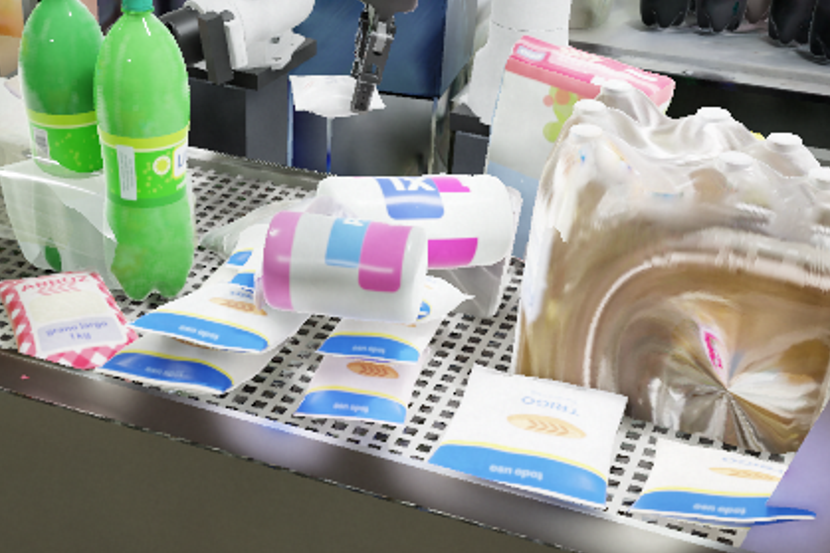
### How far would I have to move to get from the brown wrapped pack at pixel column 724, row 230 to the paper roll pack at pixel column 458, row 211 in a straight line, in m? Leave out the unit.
0.26

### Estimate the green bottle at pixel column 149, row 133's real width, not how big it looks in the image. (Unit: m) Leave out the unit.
0.09

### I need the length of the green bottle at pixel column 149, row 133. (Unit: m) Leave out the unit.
0.31

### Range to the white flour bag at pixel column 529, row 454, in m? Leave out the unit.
1.20

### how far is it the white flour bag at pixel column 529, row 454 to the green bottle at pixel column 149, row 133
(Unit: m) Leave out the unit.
0.53

